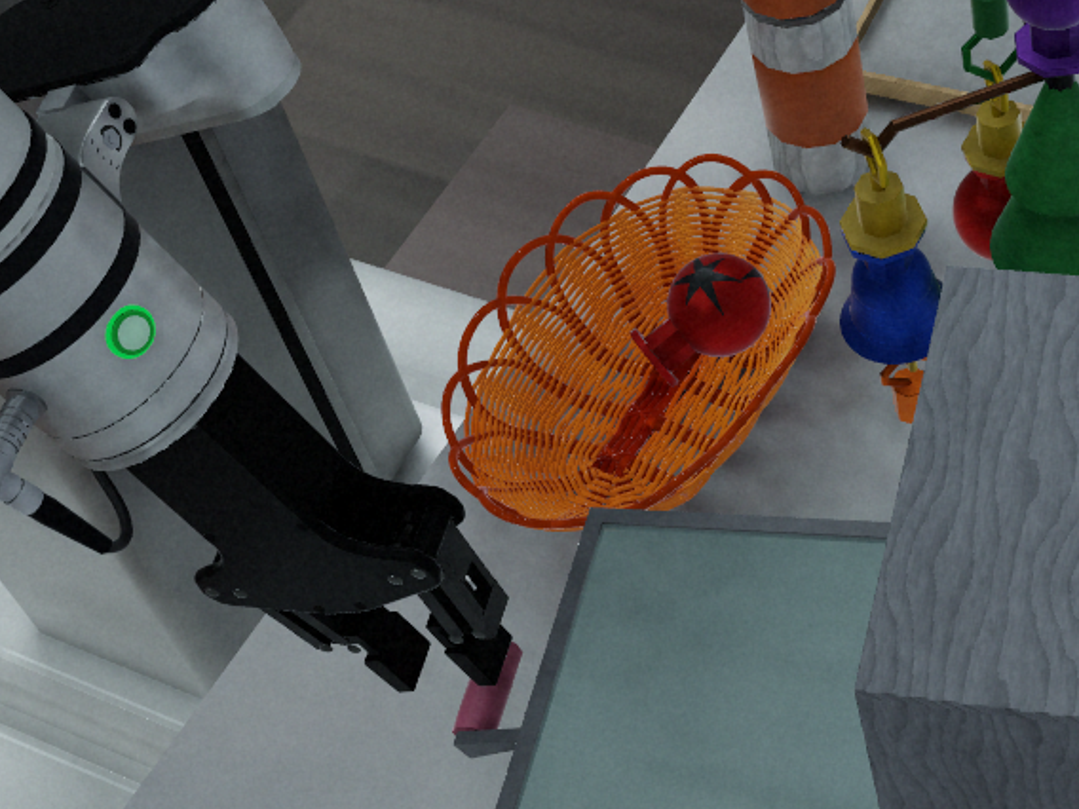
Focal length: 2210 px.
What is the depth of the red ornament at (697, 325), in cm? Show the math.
True size ≈ 5.4 cm
Edges: (655, 368), (755, 268)
Size in pixels = √((755 − 655)² + (368 − 268)²) = 141 px
Distance from the camera = focal length × true size ÷ size in pixels = 2210 × 5.4 ÷ 141 = 84.6 cm
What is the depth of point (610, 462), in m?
0.831
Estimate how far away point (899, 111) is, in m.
0.933
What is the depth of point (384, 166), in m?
2.001
